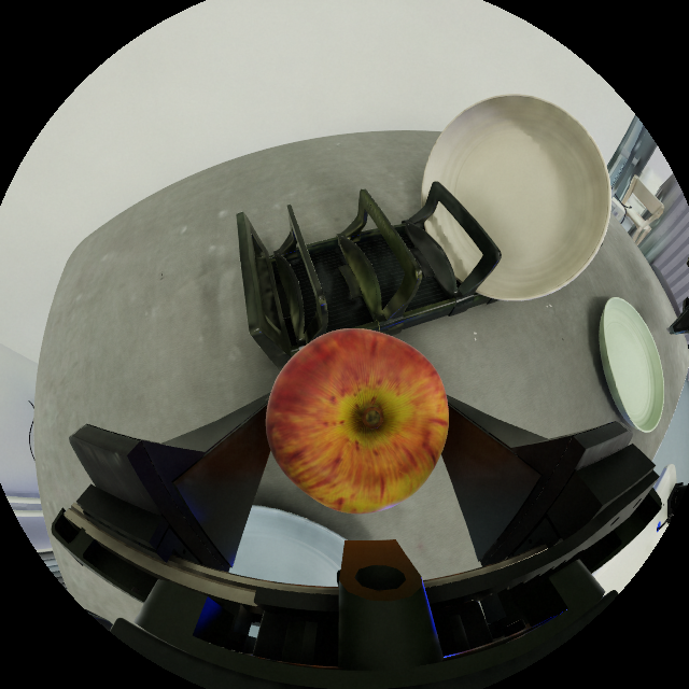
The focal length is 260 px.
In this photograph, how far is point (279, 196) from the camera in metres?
0.30

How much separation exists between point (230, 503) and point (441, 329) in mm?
213

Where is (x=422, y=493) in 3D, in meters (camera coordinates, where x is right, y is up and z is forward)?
(0.061, -0.117, 0.170)

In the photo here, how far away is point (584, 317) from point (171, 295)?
1.691 ft

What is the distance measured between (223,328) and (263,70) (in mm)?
439

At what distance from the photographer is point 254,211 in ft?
0.96

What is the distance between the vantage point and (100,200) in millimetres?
290

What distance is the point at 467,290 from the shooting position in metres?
0.20

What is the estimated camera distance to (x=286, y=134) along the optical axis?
1.205 feet

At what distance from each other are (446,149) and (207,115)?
402 mm

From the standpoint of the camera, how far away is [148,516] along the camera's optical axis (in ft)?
0.11

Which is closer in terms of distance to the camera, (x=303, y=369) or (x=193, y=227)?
(x=303, y=369)

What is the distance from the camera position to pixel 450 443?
0.09 m

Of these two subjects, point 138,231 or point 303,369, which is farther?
point 138,231

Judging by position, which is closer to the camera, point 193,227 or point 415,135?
point 193,227

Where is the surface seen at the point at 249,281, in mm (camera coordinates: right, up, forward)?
(-60, 40, 151)

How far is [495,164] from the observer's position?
17.1cm
